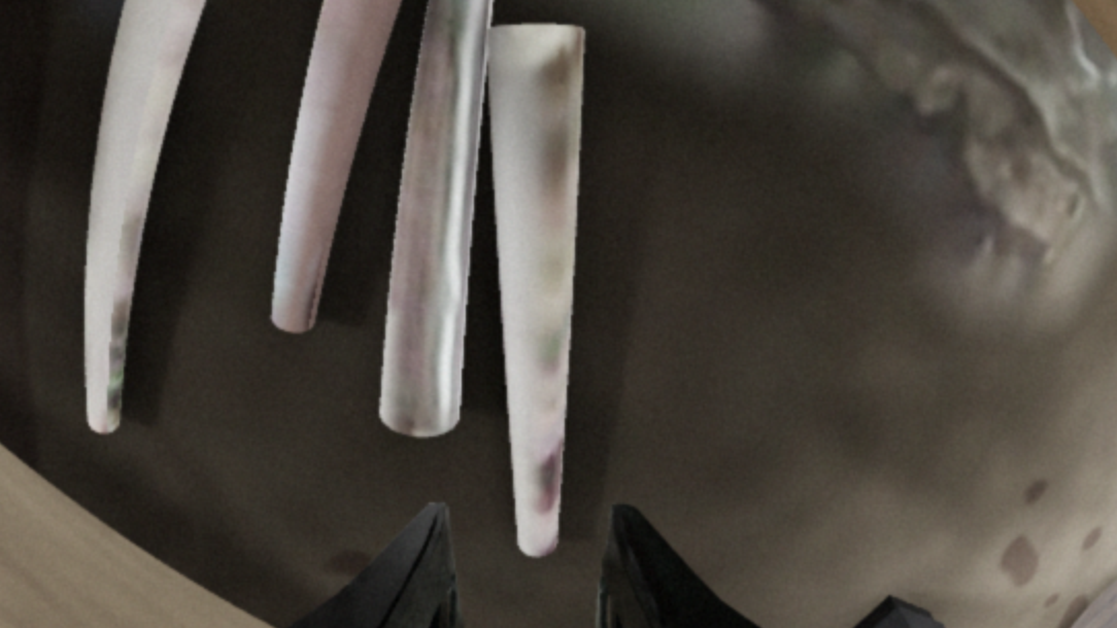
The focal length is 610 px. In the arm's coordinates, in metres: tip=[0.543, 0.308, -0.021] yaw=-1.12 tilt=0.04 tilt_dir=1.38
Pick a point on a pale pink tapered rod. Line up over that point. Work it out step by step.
Pale pink tapered rod: at (336, 93)
Going straight down, the gripper lands at: (536, 359)
Offset right in the image ≈ -0.049 m
Offset up in the image ≈ 0.071 m
Image right, in the arm's axes = (cos(yaw), sin(yaw)) = (cos(-1.12), sin(-1.12)) = (0.436, -0.900)
Image up, in the arm's axes = (-sin(yaw), cos(yaw)) = (0.900, 0.436)
Move = offset right × image right + offset up × image up = -0.049 × (0.436, -0.900) + 0.071 × (0.900, 0.436) = (0.043, 0.075) m
New position = tip + move = (0.543, 0.308) + (0.043, 0.075) = (0.586, 0.383) m
Length of the move = √(0.043² + 0.075²) = 0.086 m
Already lined up (within 0.02 m)? 0.086 ≥ 0.02, so no
